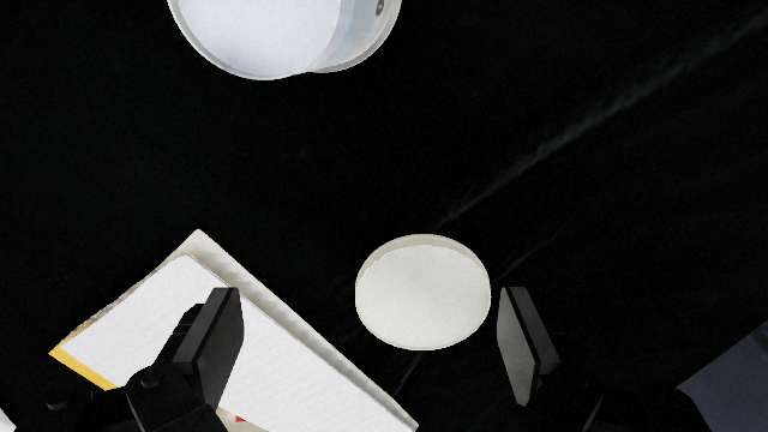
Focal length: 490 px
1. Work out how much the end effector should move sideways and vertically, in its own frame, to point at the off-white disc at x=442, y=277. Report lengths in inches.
right 1.5 in, then down 1.9 in
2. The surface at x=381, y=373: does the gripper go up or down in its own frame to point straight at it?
down
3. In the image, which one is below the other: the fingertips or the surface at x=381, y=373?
the surface at x=381, y=373
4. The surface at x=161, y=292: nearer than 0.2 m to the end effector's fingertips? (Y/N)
Y
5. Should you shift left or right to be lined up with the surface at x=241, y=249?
left
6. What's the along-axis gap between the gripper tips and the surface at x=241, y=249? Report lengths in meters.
0.106 m
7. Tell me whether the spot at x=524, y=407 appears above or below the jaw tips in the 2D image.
below
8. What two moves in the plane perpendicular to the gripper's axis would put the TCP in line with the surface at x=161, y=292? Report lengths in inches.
left 4.7 in, then down 2.3 in
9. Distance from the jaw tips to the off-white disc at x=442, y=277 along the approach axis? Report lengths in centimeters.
9.3 cm
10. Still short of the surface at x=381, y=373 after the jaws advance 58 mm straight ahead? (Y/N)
Y
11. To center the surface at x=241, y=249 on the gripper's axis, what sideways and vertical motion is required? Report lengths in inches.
left 3.0 in, then down 1.5 in
